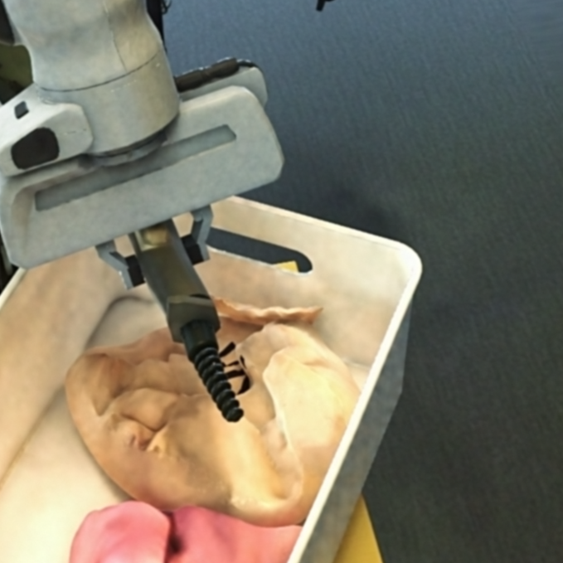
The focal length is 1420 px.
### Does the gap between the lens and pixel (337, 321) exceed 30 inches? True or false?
true

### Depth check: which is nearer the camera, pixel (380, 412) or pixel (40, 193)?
From the camera's viewpoint, the closer of pixel (380, 412) and pixel (40, 193) is pixel (40, 193).

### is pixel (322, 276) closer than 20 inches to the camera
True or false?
false

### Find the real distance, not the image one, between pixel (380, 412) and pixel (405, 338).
The straight-line distance between pixel (380, 412) and pixel (405, 338) is 2.5 inches.

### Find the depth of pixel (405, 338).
From the viewpoint of this photo, pixel (405, 338) is 44.8 inches away.

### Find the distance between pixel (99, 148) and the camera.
Pixel (99, 148) sits 35.7 inches from the camera.

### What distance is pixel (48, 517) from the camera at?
The camera's distance to pixel (48, 517) comes out to 44.5 inches.

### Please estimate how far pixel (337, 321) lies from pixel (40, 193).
The vector from pixel (337, 321) to pixel (40, 193) has a length of 13.6 inches.

